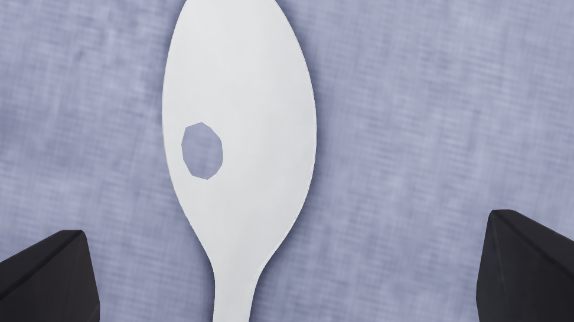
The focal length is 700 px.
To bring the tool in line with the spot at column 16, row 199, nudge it left.
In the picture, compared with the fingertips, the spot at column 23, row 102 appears higher.
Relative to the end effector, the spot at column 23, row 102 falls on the left.
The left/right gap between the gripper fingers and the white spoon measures 0.3 in left.
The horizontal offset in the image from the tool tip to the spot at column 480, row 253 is 1.5 in right.
